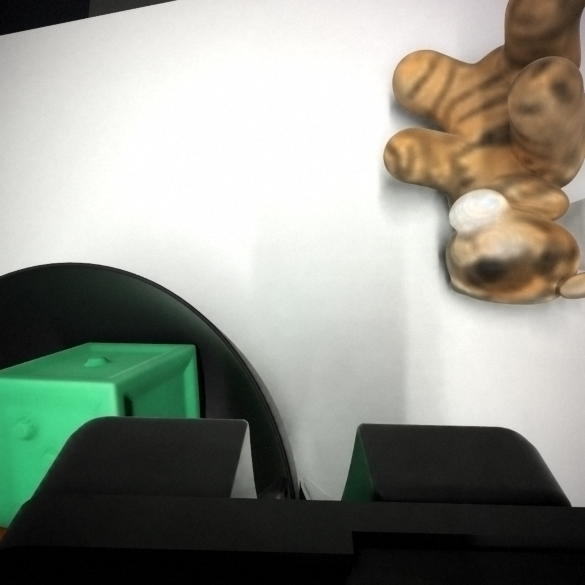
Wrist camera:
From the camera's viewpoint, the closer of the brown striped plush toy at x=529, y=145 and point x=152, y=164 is the brown striped plush toy at x=529, y=145.
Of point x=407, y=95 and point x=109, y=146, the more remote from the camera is point x=109, y=146.
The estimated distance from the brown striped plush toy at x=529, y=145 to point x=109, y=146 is 25.8cm.
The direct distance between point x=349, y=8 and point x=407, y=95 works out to 9.5cm.
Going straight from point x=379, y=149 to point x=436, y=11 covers 9.4cm.
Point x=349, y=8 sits 28.3cm from the camera.
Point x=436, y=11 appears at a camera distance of 27.0cm.
